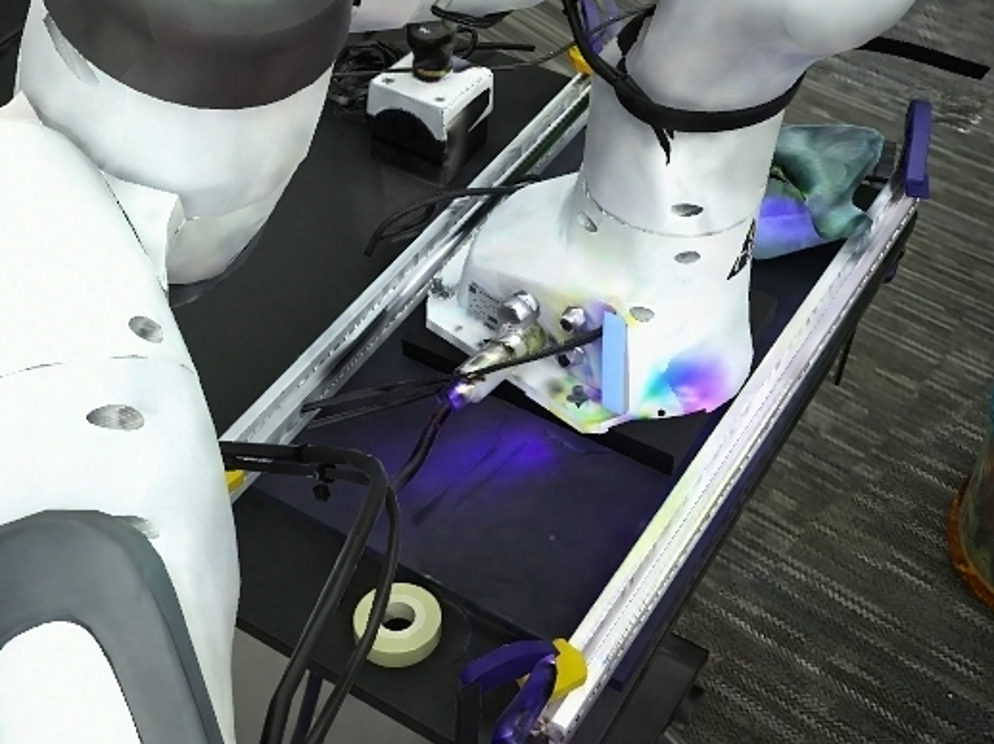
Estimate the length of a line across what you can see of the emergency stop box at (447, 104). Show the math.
Real size ≈ 9.9 cm
Edges: (376, 76), (487, 120)
Apparent size = √((487 − 376)² + (120 − 76)²) = 119 px
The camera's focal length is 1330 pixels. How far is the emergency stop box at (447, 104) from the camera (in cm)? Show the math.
Distance from the camera = focal length × real size ÷ apparent size = 1330 × 9.9 ÷ 119 = 110.6 cm
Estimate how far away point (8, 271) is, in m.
0.391
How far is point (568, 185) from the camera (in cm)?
85.9
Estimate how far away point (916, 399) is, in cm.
211.2
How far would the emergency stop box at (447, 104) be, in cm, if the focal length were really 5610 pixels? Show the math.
Distance from the camera = focal length × real size ÷ apparent size = 5610 × 9.9 ÷ 119 = 466.7 cm
